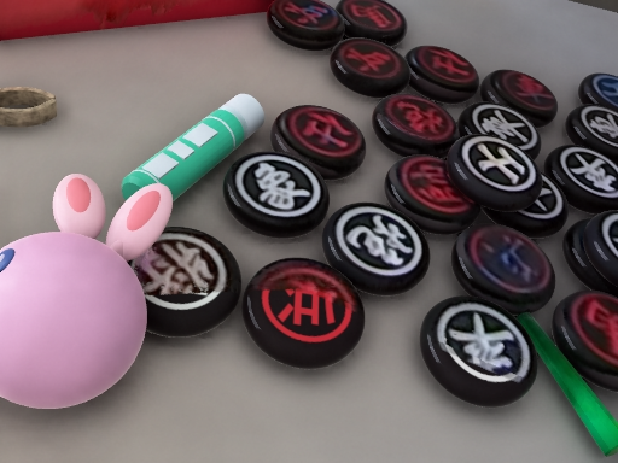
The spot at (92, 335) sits 17.0 cm from the camera.
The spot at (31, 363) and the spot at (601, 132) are 31.3 cm apart.
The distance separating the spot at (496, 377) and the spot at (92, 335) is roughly 13.9 cm.
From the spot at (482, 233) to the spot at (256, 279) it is 10.5 cm.
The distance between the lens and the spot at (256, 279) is 23.2 cm.
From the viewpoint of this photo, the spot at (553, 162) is 32.6 cm away.
